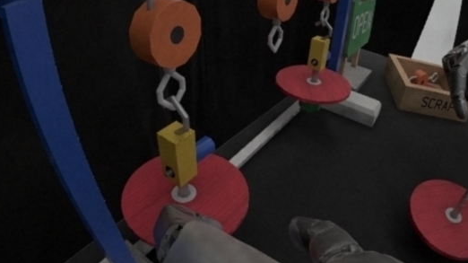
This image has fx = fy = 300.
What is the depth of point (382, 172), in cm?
42.9
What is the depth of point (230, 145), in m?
0.460
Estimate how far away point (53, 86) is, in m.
0.119
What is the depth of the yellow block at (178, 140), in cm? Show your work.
Actual size ≈ 3.0 cm
Edge pixels: (158, 144), (195, 138)
Size in pixels = √((195 - 158)² + (144 - 138)²) = 37 px
Distance = focal length × actual size / size in pixels = 300 × 3.0 / 37 = 24.3 cm
